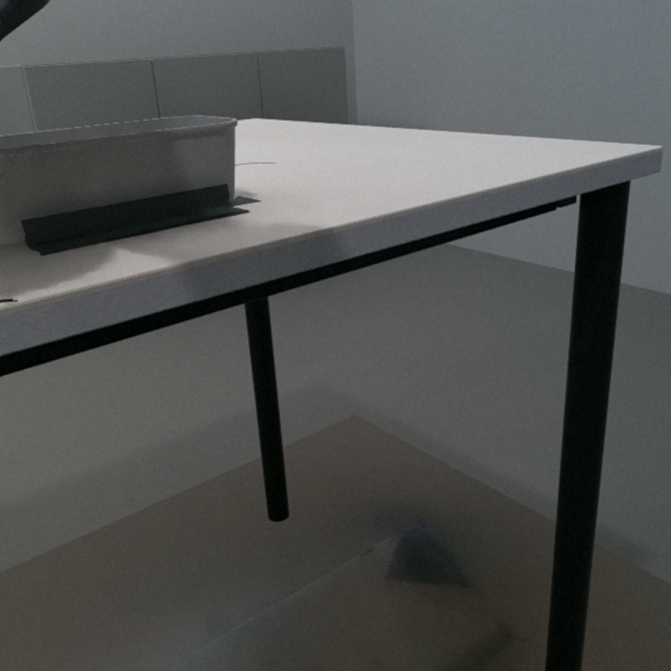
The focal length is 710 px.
1. Any idea how far pixel (665, 569) is from the gray plastic basket @ (87, 199)? [m]
1.14
2. Range to pixel (432, 416)? [m]
1.73
3. Estimate depth: the gray plastic basket @ (87, 199). [m]
0.44
4. the camera and pixel (95, 489) more than 3 m apart?
No
5. Does pixel (665, 569) or pixel (78, 107) sit farther from the camera?
pixel (78, 107)
